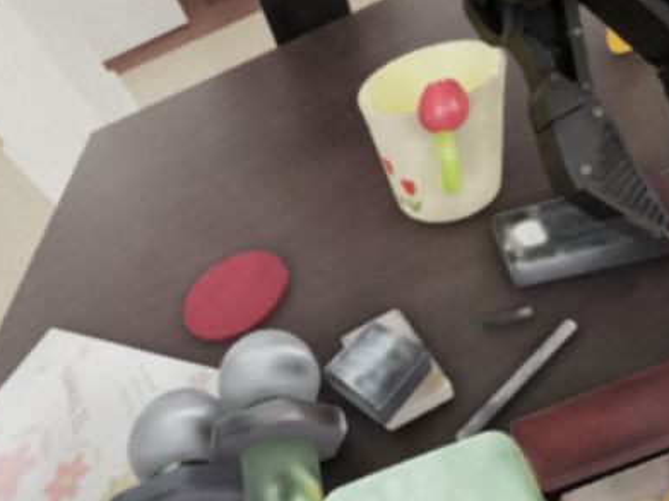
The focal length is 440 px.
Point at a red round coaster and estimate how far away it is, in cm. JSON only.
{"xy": [262, 274], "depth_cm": 35.2}
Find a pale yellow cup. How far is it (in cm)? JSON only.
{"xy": [444, 153], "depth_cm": 24.2}
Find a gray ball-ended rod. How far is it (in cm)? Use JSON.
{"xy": [182, 498], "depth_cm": 18.9}
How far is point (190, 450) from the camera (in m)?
0.211
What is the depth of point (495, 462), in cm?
17.2
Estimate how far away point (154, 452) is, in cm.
20.9
